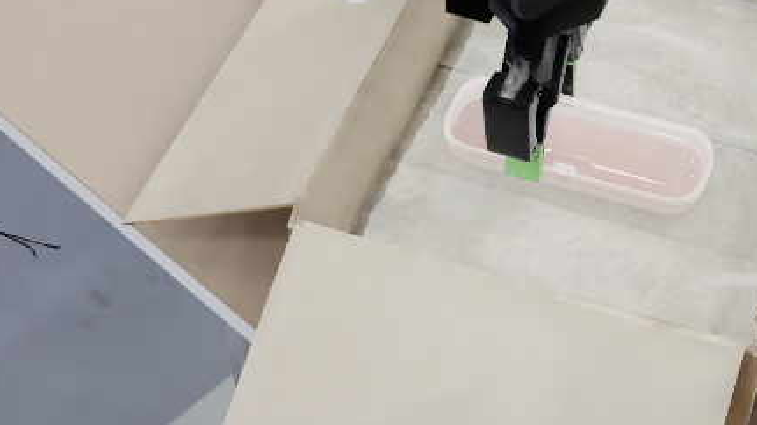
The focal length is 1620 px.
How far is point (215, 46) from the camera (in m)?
1.08
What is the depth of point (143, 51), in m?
1.08
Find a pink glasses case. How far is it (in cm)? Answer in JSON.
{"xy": [684, 155], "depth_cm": 96.1}
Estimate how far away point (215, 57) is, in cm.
107.5
